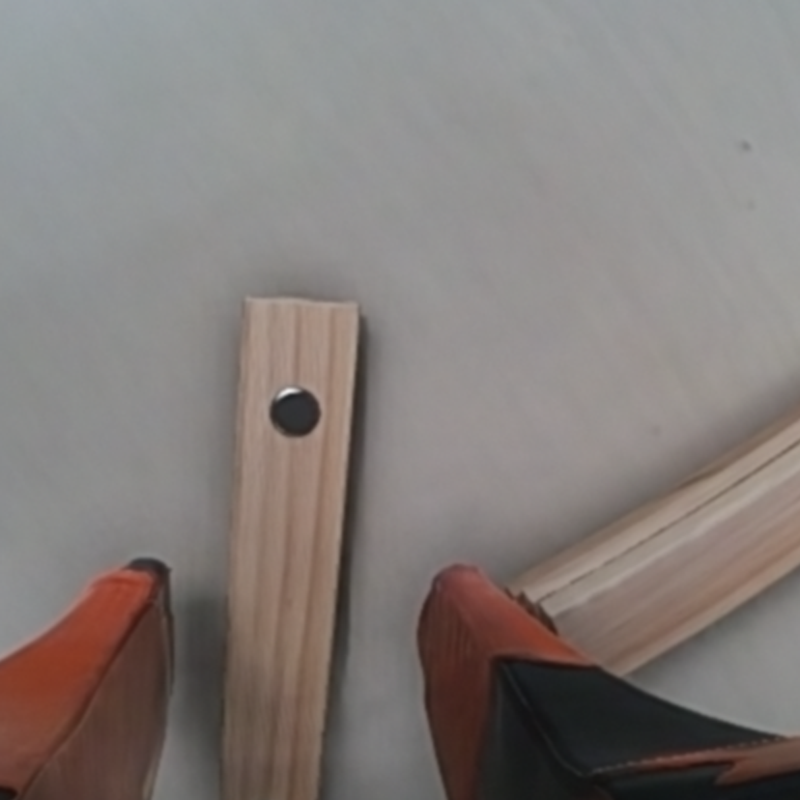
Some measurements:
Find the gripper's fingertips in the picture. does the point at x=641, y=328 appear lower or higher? higher
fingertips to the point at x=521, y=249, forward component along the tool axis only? approx. 2.0 cm
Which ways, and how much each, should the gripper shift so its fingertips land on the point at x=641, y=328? right by 5.7 cm, up by 3.9 cm and forward by 1.9 cm
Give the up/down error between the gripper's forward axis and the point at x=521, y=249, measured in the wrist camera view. up by 5.1 cm
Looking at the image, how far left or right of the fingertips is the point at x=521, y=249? right by 3.5 cm
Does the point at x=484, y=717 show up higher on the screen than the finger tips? no
